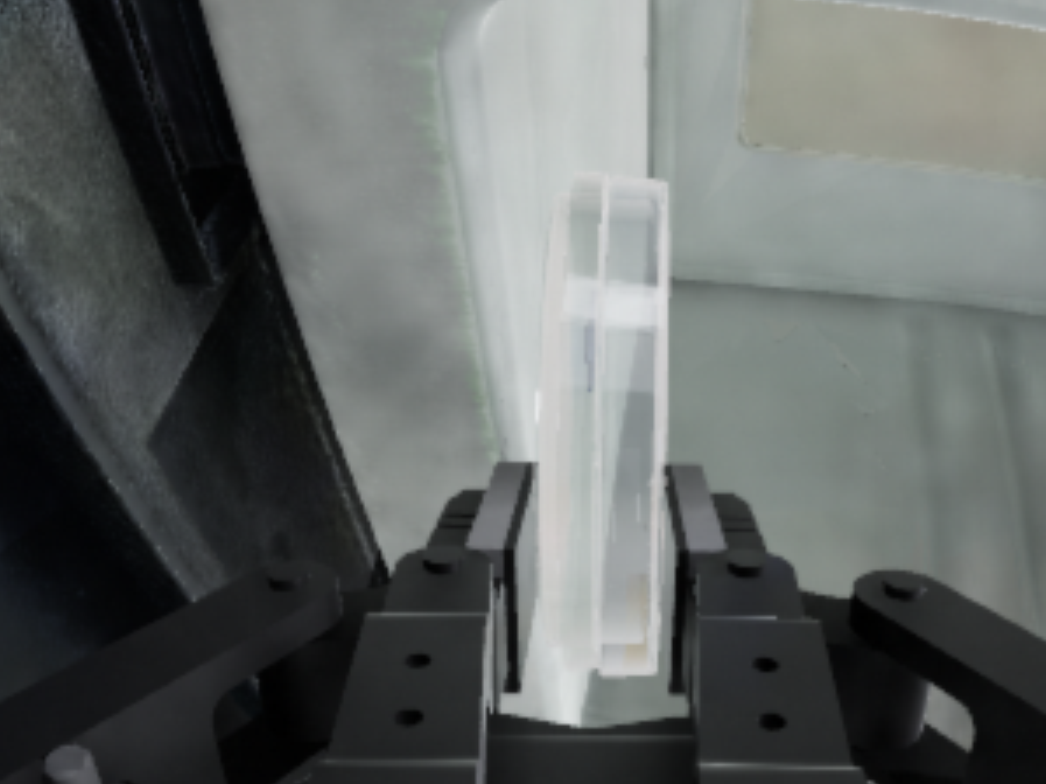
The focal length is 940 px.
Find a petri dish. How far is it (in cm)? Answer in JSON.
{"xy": [568, 516], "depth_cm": 13.7}
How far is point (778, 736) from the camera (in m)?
0.072
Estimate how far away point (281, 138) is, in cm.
11.6
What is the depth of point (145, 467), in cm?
13.1
